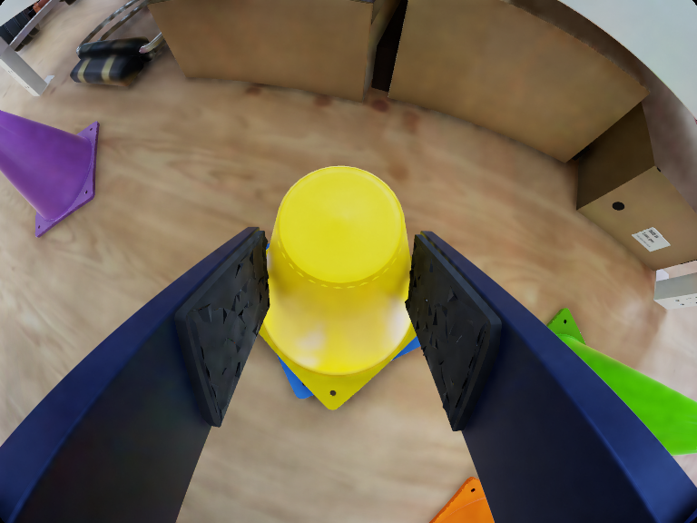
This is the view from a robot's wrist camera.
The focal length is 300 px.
### Which one is closer up, the striped padded cylinder @ column 110, row 69 or pixel column 285, row 399?
pixel column 285, row 399

### Report the depth value at the purple cone @ column 66, row 177. Use cm. Round it.
22 cm

### Given pixel column 238, row 34 and pixel column 338, row 103, return the one closer to the camera.
pixel column 238, row 34

### Which of pixel column 254, row 335 and pixel column 580, row 266 is at the greater distance from the camera?
pixel column 580, row 266

### Tell me the distance from the viewpoint to pixel column 436, row 107. Use cm. Round it.
27 cm

### I need to know if pixel column 398, row 350 is closer than 40 cm to the camera. True or false?
true

### Tell me how far it is between the striped padded cylinder @ column 110, row 69 and the purple cone @ column 66, row 177. Use cm. Round it.
18 cm

